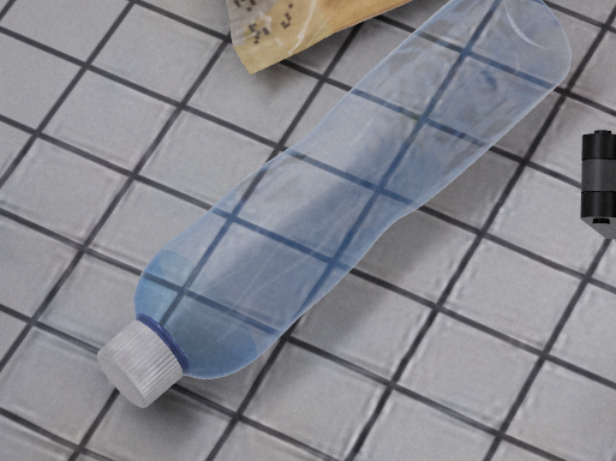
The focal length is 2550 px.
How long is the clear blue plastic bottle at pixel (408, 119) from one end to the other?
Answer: around 20.5 cm
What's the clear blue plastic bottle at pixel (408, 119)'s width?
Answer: around 4.9 cm
